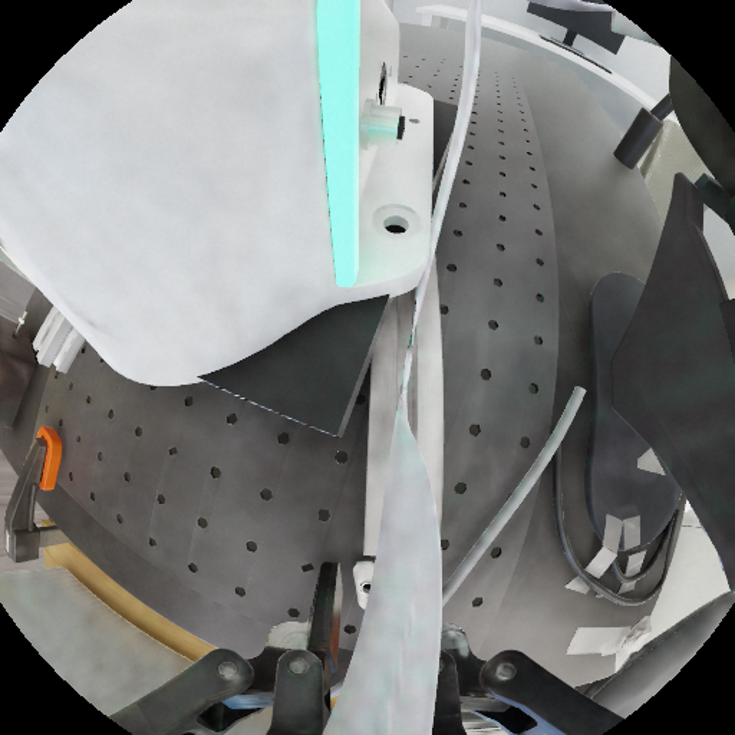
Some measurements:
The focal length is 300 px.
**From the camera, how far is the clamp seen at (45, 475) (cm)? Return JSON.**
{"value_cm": 9.7}

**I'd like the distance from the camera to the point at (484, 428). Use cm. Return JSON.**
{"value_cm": 12.0}

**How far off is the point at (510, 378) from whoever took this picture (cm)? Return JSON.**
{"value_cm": 12.6}

